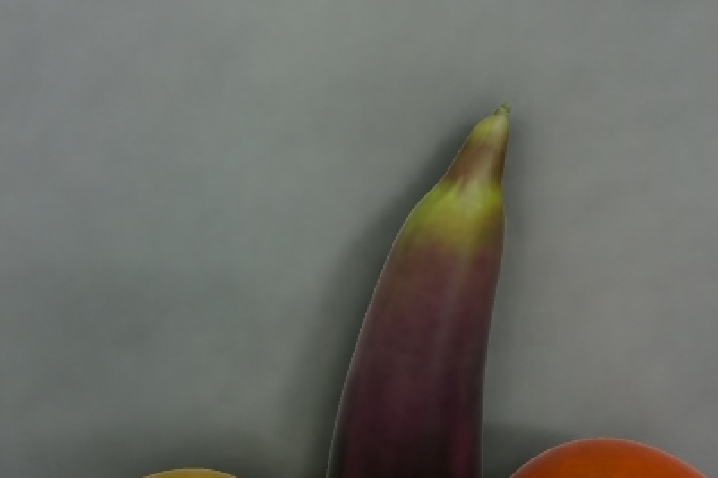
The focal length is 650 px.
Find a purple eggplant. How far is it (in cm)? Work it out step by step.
Position in the image: (421, 351)
Opposite edges: (360, 333), (488, 343)
Span in pixels = sqrt((488 - 360)^2 + (343 - 333)^2) = 128 px
Real span ≈ 3.4 cm
Distance from the camera = focal length * real span / span in pixels = 650 * 3.4 / 128 = 17.3 cm
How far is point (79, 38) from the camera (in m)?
0.185
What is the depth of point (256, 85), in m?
0.186
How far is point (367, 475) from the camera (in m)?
0.162
